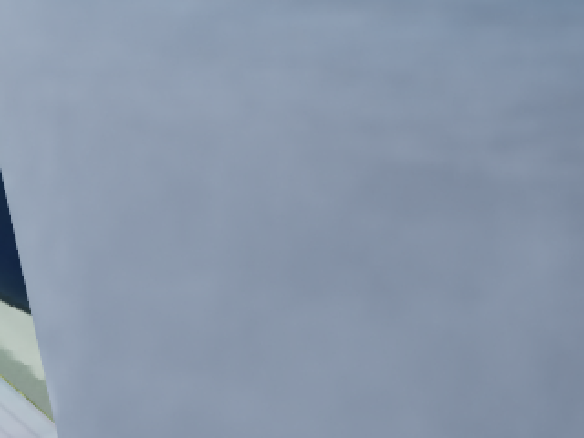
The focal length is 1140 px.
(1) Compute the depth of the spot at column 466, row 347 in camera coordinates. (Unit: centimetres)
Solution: About 5cm
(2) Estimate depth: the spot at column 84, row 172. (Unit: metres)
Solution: About 0.05m
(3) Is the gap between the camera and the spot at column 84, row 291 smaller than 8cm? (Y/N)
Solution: Y
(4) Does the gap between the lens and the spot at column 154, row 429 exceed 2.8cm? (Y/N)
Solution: Y
